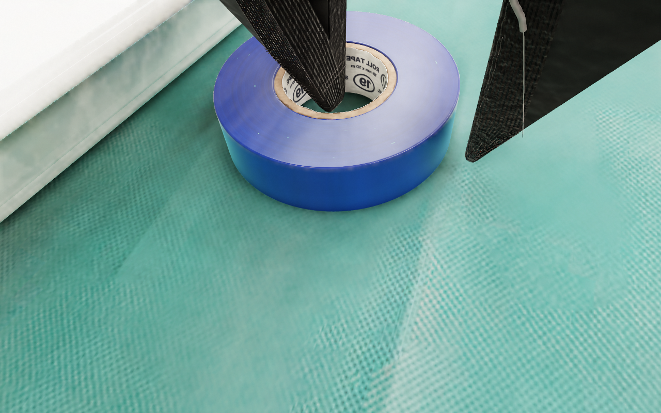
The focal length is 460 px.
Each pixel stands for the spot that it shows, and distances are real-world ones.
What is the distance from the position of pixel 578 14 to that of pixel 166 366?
4.26 inches

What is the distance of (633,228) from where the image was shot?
0.403 ft

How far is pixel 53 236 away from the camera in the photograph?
134 millimetres

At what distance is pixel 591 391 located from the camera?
0.10 m

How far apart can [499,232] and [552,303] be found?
23 mm

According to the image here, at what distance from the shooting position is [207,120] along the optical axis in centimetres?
16.1

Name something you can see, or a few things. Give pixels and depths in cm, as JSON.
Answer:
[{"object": "blue tape", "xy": [250, 106], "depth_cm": 13.4}]

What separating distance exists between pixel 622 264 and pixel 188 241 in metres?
0.12

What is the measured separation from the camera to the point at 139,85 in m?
0.16

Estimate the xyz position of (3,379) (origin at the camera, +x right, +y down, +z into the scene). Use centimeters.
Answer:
(-7.8, 4.1, 11.0)

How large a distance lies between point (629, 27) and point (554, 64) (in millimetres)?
15

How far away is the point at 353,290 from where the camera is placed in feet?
0.39

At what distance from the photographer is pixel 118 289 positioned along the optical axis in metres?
0.12

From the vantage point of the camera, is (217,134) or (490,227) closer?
(490,227)

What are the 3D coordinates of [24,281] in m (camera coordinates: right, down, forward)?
(-0.084, 0.021, 0.126)

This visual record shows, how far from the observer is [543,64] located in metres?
0.08

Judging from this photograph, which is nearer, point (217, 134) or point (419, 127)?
point (419, 127)

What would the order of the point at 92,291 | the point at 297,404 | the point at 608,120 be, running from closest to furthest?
the point at 297,404, the point at 92,291, the point at 608,120
